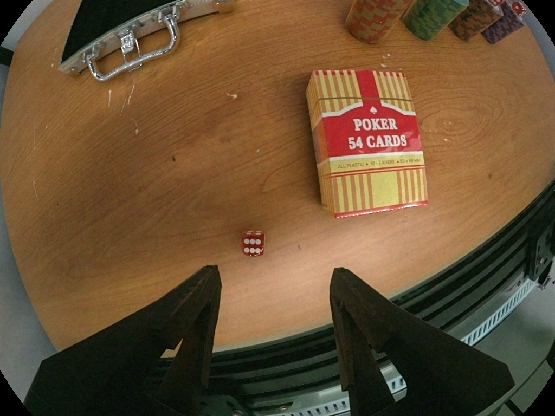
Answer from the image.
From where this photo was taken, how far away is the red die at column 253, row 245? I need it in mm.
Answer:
151
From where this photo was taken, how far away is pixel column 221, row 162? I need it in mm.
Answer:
162
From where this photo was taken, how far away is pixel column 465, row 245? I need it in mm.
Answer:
165
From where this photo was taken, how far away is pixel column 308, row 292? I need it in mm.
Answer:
170
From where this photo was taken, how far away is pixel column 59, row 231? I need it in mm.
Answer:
170
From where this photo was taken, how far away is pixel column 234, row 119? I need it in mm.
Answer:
158
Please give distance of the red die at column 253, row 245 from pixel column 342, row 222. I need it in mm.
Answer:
69
